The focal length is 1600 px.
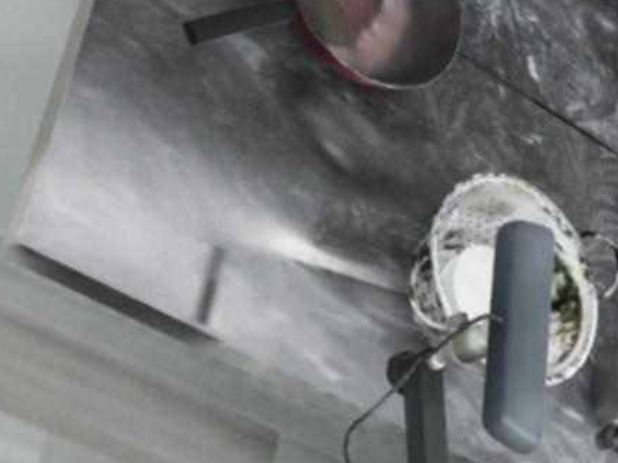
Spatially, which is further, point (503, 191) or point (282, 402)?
point (282, 402)

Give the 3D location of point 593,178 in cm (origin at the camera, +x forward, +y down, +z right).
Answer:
(206.3, -6.9, 36.7)

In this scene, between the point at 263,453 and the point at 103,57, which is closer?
the point at 103,57

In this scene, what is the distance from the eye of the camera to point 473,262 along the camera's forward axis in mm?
1829

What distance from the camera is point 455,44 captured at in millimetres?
1920

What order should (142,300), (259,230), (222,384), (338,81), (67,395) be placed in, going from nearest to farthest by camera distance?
(142,300), (259,230), (338,81), (67,395), (222,384)

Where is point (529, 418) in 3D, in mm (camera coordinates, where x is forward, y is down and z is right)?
(1129, 132, 155)

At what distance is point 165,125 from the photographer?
65.97 inches

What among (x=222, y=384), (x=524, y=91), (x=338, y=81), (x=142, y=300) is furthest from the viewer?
(x=222, y=384)

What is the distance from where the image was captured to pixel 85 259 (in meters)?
1.566

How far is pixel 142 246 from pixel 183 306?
73 millimetres

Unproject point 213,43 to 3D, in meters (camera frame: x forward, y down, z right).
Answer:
(1.751, -0.206, -0.104)

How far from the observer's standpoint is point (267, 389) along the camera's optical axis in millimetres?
2984

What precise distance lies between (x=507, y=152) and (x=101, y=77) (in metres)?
0.572

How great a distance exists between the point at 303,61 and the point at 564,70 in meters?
0.440

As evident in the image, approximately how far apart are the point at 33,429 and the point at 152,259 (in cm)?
113.7

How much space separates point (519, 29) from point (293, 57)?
39.1 cm

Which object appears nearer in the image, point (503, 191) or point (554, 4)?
point (503, 191)

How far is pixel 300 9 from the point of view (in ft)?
6.038

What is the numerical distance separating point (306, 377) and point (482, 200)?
308 mm

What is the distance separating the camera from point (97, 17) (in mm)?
1667

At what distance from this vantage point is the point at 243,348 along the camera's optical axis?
5.398ft

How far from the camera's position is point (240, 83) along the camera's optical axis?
69.14 inches
